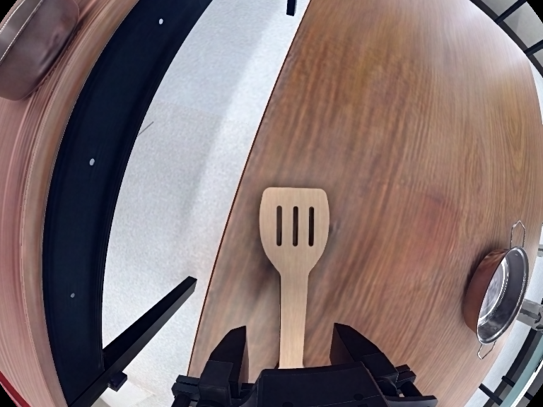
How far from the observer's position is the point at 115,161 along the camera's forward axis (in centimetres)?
23.0

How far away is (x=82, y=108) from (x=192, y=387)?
0.781 feet

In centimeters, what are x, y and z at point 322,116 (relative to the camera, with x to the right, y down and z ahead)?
(3.5, -6.0, 14.4)

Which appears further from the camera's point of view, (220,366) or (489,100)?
(489,100)

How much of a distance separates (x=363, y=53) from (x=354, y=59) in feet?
0.039

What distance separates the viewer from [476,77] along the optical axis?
0.475ft

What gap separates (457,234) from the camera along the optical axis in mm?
144

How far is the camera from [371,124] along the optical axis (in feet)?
0.473

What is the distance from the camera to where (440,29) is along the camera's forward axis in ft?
0.476

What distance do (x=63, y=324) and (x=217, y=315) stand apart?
23.6 centimetres

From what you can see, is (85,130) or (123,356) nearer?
(85,130)

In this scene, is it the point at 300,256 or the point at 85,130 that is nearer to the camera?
the point at 300,256

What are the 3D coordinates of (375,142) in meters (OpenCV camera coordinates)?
(0.074, -0.043, 0.144)

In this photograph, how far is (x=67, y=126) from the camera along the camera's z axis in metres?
0.138

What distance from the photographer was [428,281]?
0.470ft

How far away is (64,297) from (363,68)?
39.0cm

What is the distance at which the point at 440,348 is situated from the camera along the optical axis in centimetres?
14.3
